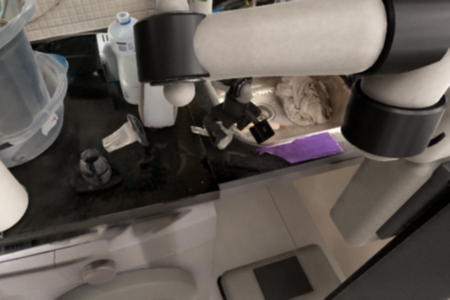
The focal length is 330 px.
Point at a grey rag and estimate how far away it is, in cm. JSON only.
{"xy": [312, 100], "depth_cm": 110.7}
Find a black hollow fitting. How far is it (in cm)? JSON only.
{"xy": [87, 171], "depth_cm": 72.3}
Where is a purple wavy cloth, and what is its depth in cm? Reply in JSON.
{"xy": [313, 142], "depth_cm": 82.3}
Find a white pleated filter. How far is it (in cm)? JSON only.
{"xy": [125, 137], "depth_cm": 79.6}
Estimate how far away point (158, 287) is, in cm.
90.4
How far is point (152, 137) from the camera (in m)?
0.856
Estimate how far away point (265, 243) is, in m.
1.644
